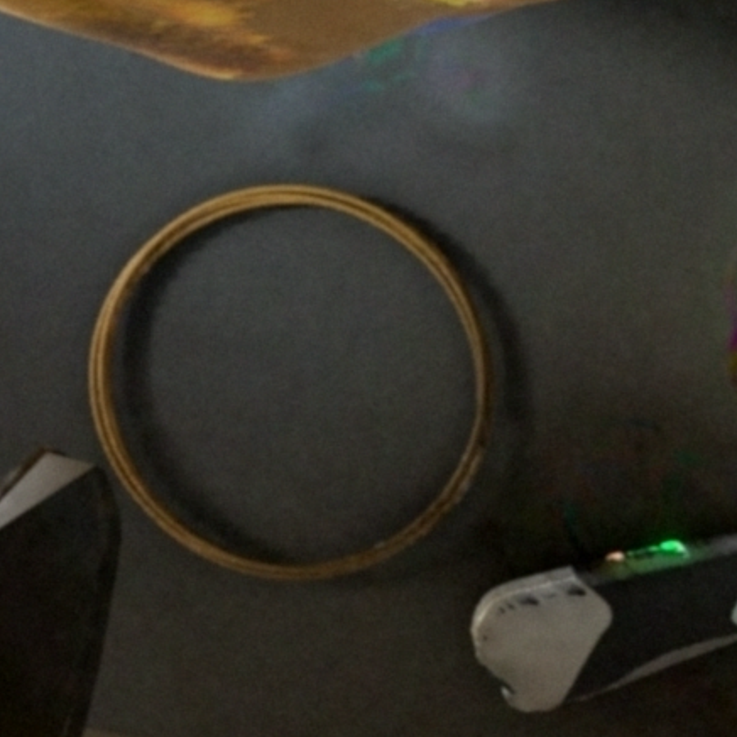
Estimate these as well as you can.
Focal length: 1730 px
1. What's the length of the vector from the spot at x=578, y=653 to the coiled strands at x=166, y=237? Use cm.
~17.8 cm.
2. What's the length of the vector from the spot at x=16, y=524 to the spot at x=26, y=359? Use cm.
~42.3 cm.
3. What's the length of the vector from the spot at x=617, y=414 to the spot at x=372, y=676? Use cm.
~12.1 cm.
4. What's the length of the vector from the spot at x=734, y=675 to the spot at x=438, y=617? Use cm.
~9.8 cm.
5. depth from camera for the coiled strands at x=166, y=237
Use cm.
~53.0 cm.
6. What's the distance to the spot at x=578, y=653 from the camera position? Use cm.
~52.6 cm.
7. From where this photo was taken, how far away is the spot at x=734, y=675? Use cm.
~55.3 cm.
